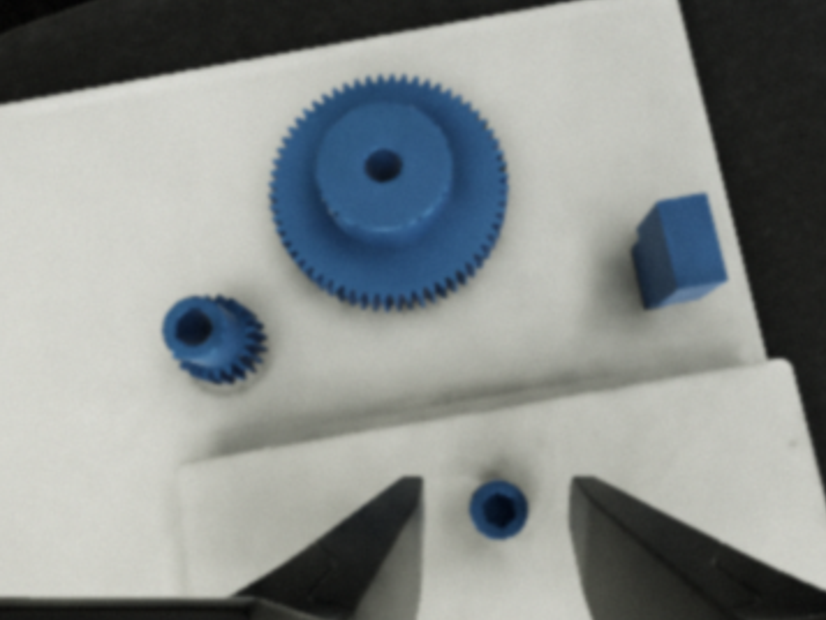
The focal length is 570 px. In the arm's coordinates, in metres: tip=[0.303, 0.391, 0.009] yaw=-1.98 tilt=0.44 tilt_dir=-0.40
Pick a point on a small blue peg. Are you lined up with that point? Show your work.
Small blue peg: pixel (496, 503)
Spot straight below the gripper: (491, 498)
Gap right in the picture ≈ 0.000 m
Gap up in the picture ≈ -0.001 m
Picture right, in the arm's axes = (cos(yaw), sin(yaw)) = (cos(-1.98), sin(-1.98)) = (-0.398, -0.917)
Picture up, in the arm's axes = (-sin(yaw), cos(yaw)) = (0.917, -0.398)
Move = gap right * picture right + gap up * picture up = 0.000 * (-0.398, -0.917) + (-0.001) * (0.917, -0.398) = (-0.001, 0.000) m
Goal = tip + move = (0.303, 0.391) + (-0.001, 0.000) = (0.302, 0.391) m
Distance to move = sqrt((-0.001)^2 + 0.000^2) = 0.001 m
Lined up (within 0.02 m)? 0.001 < 0.02, so yes
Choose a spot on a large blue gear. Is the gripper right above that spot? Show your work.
Large blue gear: pixel (357, 204)
Spot straight below the gripper: (491, 498)
Gap right in the picture ≈ -0.031 m
Gap up in the picture ≈ 0.069 m
Picture right, in the arm's axes = (cos(yaw), sin(yaw)) = (cos(-1.98), sin(-1.98)) = (-0.398, -0.917)
Picture up, in the arm's axes = (-sin(yaw), cos(yaw)) = (0.917, -0.398)
Move = gap right * picture right + gap up * picture up = -0.031 * (-0.398, -0.917) + 0.069 * (0.917, -0.398) = (0.076, 0.001) m
Goal = tip + move = (0.303, 0.391) + (0.076, 0.001) = (0.379, 0.392) m
Distance to move = sqrt(0.076^2 + 0.001^2) = 0.076 m
Lined up (within 0.02 m)? 0.076 >= 0.02, so no
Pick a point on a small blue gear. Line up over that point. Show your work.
Small blue gear: pixel (216, 338)
Spot straight below the gripper: (491, 498)
Gap right in the picture ≈ -0.064 m
Gap up in the picture ≈ 0.037 m
Picture right, in the arm's axes = (cos(yaw), sin(yaw)) = (cos(-1.98), sin(-1.98)) = (-0.398, -0.917)
Picture up, in the arm's axes = (-sin(yaw), cos(yaw)) = (0.917, -0.398)
Move = gap right * picture right + gap up * picture up = -0.064 * (-0.398, -0.917) + 0.037 * (0.917, -0.398) = (0.059, 0.044) m
Goal = tip + move = (0.303, 0.391) + (0.059, 0.044) = (0.362, 0.435) m
Distance to move = sqrt(0.059^2 + 0.044^2) = 0.074 m
Lined up before moving (within 0.02 m)? 0.074 >= 0.02, so no
